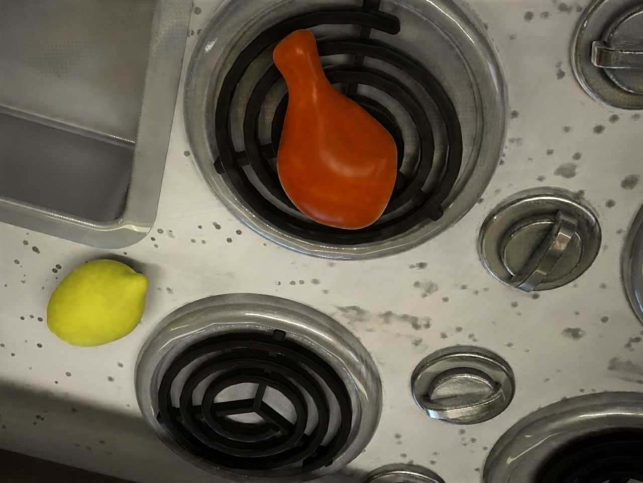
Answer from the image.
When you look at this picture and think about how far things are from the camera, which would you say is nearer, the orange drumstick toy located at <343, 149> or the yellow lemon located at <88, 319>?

the orange drumstick toy

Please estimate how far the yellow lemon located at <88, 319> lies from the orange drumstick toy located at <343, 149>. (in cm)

roughly 14.6 centimetres

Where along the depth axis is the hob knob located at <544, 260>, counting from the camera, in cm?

roughly 31.1 centimetres

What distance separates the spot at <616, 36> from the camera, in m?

roughly 0.266 metres

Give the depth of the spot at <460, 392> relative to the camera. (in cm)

roughly 36.9 centimetres

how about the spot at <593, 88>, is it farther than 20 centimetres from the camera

yep

